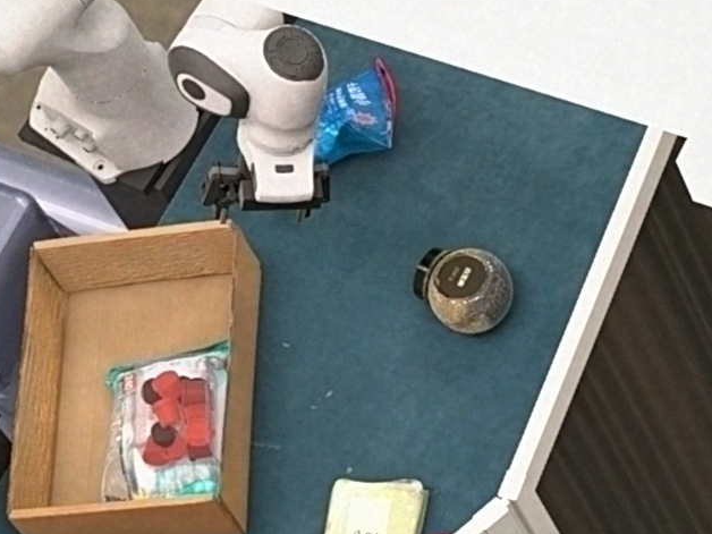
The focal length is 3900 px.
Operator: Calculate the distance from the pale yellow packet at x=372, y=524 to the brown box at x=61, y=437. Round it. Reply in plain English.
Robot: Around 0.4m.
Operator: distance camera pixel x=396, y=260
Round it. Reply in plain English.
Robot: Pixel x=396, y=260 sits about 4.7m away.
Operator: Please estimate how far pixel x=542, y=384 lies from pixel x=462, y=78. Round it. Reply in plain English.
Robot: They're about 0.4m apart.
Operator: How far from the camera would you say the jar at x=466, y=280 is? Round it. Reply in plain English.
Robot: Depth: 4.5m.
Operator: Camera-to-pale yellow packet at x=372, y=524 range? Round it. Reply in plain English.
Robot: Estimated at 4.5m.
Operator: Say the depth of the brown box at x=61, y=437. Round it. Reply in plain English.
Robot: Approximately 4.7m.
Operator: Pixel x=289, y=171 is less than 2m from camera, true? (yes/no)
Robot: no
